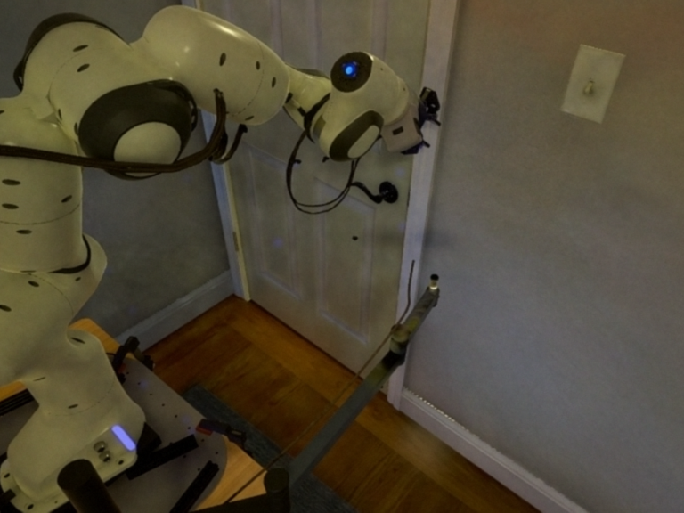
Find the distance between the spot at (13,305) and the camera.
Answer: 25.4 inches
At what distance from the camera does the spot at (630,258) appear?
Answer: 38.3 inches
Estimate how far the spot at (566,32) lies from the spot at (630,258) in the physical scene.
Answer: 18.3 inches
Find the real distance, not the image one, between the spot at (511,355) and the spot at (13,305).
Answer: 44.7 inches
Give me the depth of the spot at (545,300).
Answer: 46.1 inches
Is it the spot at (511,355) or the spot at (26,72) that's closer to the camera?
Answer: The spot at (26,72)
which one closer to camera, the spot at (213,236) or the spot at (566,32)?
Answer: The spot at (566,32)
